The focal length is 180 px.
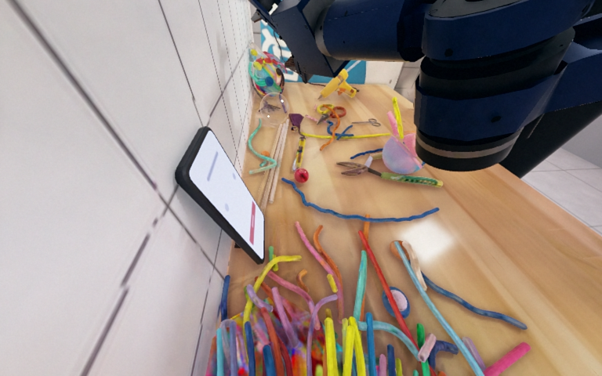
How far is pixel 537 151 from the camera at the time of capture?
51.2 cm

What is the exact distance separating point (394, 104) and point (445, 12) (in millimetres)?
198

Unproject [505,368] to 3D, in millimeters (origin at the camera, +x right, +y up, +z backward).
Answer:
(197, -174, -173)

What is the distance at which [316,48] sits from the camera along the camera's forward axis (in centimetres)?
20.5

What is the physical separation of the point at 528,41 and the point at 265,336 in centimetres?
26.7

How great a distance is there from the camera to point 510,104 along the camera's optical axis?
0.096 m

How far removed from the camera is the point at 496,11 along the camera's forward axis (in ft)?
0.244

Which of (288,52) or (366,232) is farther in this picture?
(288,52)

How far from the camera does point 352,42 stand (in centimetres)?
15.1

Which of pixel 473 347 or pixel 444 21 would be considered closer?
pixel 444 21

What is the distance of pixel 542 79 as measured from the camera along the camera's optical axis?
0.291ft

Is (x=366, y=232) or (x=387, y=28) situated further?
(x=366, y=232)

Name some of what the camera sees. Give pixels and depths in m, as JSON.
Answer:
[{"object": "phone", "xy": [230, 191], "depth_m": 0.185}, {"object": "long magenta rod", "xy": [511, 354], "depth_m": 0.181}, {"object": "long light-blue strand", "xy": [464, 352], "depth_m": 0.166}, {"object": "long blue strand", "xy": [365, 218], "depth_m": 0.283}]

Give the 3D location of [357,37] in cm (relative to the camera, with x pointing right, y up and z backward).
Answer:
(4.5, 12.0, -14.3)

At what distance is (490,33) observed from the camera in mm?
80

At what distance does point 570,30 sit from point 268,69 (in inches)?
24.60

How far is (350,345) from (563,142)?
31.35 inches

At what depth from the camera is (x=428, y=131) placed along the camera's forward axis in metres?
0.131
